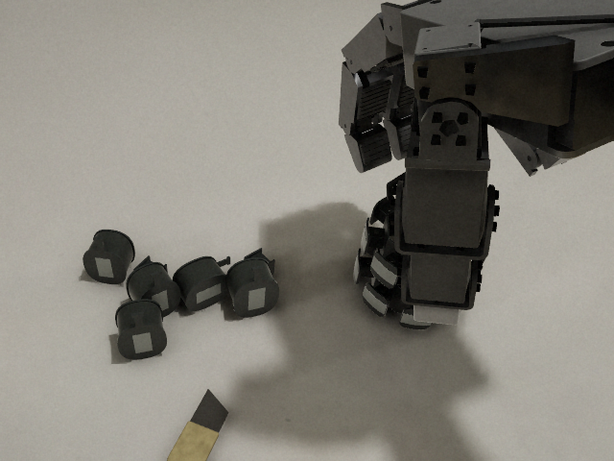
Operator: Please report the distance between the lens and the black rounded block near [201, 290]. No need to be exact.
Robot: Maybe 36 centimetres.
Operator: Please compute the straight-line distance between point [295, 269] and the black rounded block near [201, 290]. No need to be exact.
Robot: Roughly 8 centimetres.
Operator: how far away is point [455, 65] from the camera in this shot
No need to be exact.
Robot: Point [455, 65] sits about 17 centimetres away.
Operator: Work out how far point [54, 332] is from point [167, 229]. No need to be exact.
Robot: approx 11 centimetres
Operator: Depth of point [54, 332] from the viewer? No need to be exact.
Robot: 35 centimetres from the camera.
Operator: Which would the camera see as farther away: point [295, 269] or point [277, 156]?
Robot: Point [277, 156], it's more distant.
Operator: Is point [249, 223] more distant from the camera than 60 centimetres? (yes/no)
Robot: no
